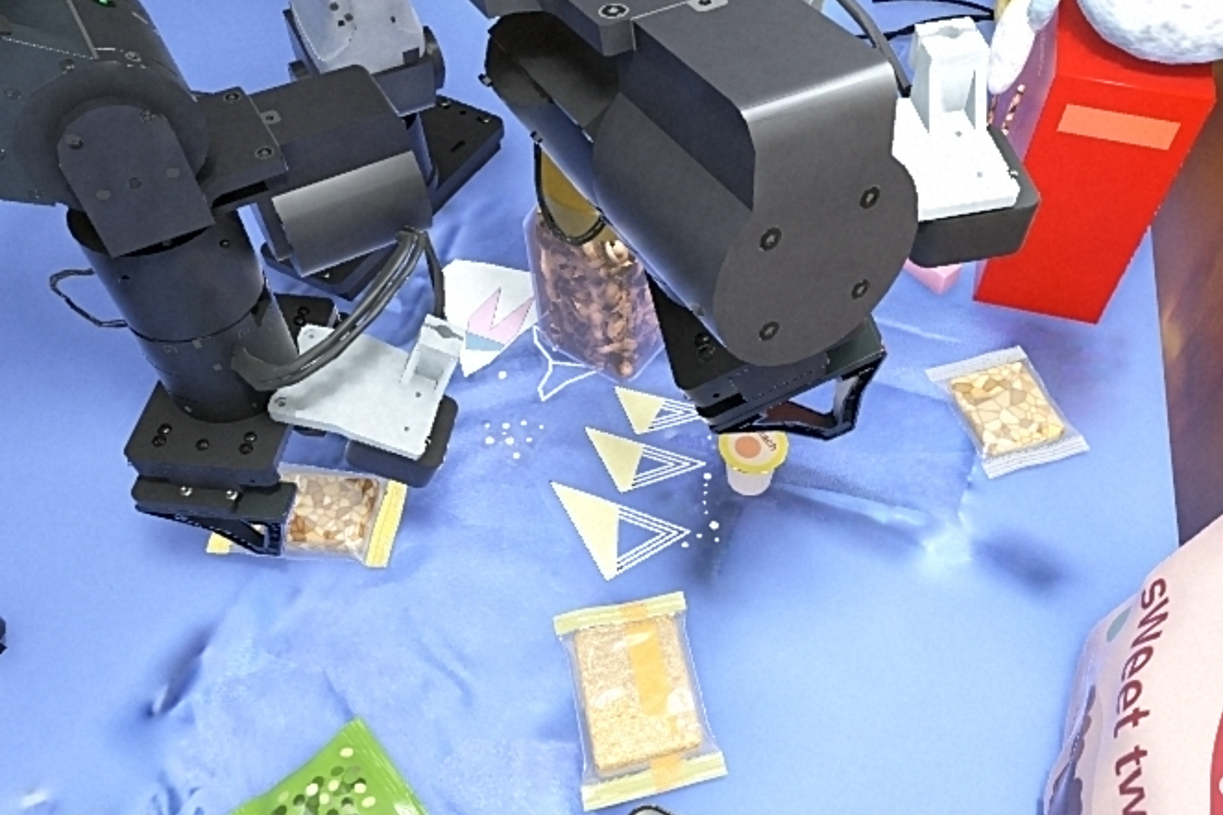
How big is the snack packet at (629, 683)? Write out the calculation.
Actual size ~ 9.9 cm
Edges: (610, 606), (656, 792)
Apparent size = sqrt((656 - 610)**2 + (792 - 606)**2) = 192 px
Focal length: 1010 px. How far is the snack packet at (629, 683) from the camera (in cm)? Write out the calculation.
Depth = focal length * actual size / apparent size = 1010 * 9.9 / 192 = 52.1 cm
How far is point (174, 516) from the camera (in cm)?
47.2
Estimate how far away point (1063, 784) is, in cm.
45.5
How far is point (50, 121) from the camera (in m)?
0.31
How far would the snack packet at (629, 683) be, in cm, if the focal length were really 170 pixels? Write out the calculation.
Depth = focal length * actual size / apparent size = 170 * 9.9 / 192 = 8.8 cm
